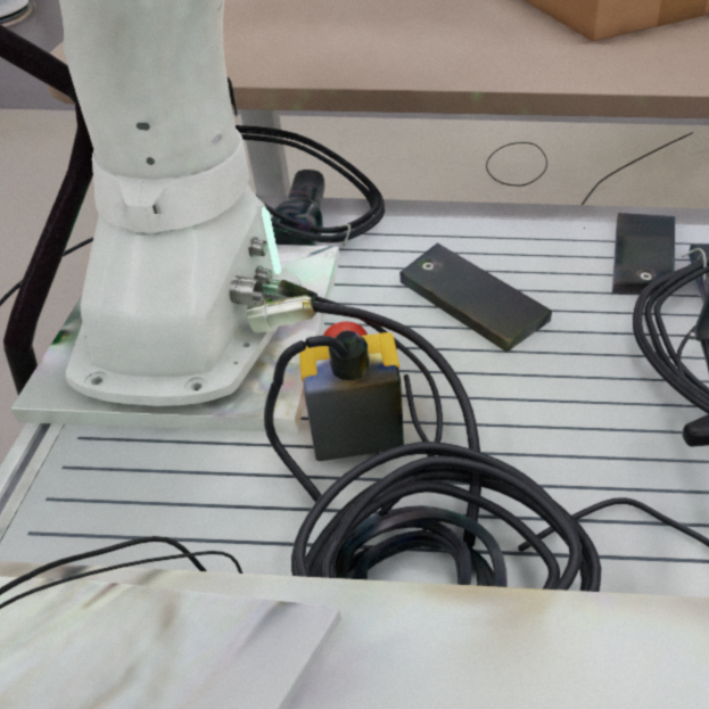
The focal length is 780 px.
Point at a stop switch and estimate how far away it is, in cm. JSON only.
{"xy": [346, 425], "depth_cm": 57.4}
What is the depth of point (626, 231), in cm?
81.2
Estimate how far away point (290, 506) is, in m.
0.568
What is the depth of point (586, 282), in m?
0.769
